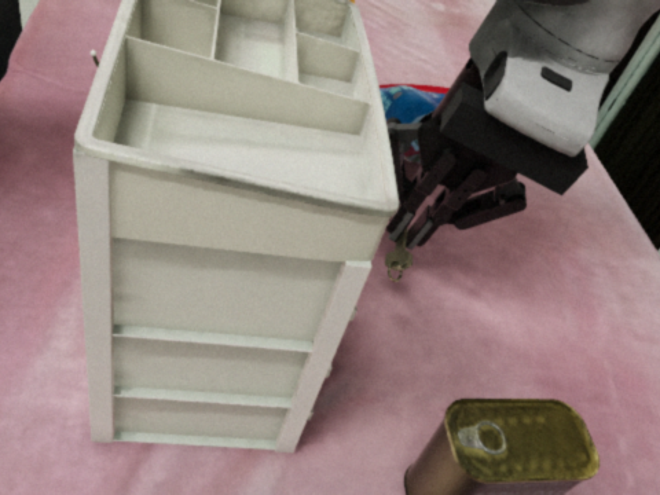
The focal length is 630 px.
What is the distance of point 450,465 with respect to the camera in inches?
14.79

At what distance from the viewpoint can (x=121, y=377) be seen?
369 millimetres

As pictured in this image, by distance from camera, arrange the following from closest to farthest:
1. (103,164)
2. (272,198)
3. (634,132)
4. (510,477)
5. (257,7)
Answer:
(103,164), (272,198), (510,477), (257,7), (634,132)

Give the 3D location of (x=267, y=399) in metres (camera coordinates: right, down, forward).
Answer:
(-0.039, 0.095, 0.393)

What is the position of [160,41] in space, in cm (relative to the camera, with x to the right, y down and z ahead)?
(-9.9, -12.0, 36.5)

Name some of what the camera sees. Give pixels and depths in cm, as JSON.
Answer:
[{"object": "keys", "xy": [399, 261], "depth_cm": 52.2}]

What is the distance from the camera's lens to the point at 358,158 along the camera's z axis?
13.35 inches

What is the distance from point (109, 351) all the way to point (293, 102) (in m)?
0.166

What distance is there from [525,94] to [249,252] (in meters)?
0.189

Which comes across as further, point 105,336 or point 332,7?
point 332,7

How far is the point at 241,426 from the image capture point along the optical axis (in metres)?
0.420

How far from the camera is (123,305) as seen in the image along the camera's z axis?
32.1 cm

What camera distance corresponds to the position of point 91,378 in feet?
1.164

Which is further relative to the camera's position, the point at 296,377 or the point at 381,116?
the point at 296,377

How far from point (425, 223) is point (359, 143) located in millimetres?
191

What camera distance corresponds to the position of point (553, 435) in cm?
39.6

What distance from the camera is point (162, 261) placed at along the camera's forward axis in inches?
11.79

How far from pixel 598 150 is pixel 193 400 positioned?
1.552 meters
